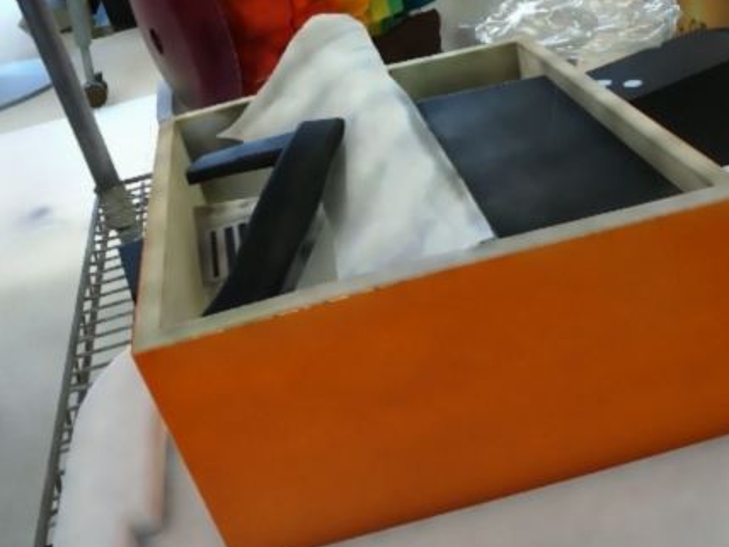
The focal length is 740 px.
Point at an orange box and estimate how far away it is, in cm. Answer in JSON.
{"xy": [368, 222], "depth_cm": 18.9}
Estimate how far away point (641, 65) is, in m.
0.514
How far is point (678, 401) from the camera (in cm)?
18.0
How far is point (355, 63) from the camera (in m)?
0.228
